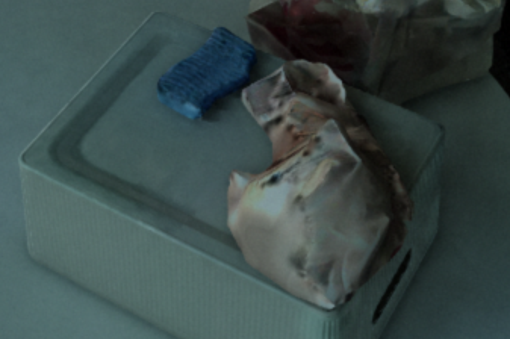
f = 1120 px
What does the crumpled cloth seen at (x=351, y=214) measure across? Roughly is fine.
About 16 cm across.
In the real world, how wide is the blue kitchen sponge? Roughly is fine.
Maybe 6 cm.
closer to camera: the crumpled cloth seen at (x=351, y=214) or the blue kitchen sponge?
The crumpled cloth is nearer the lens.
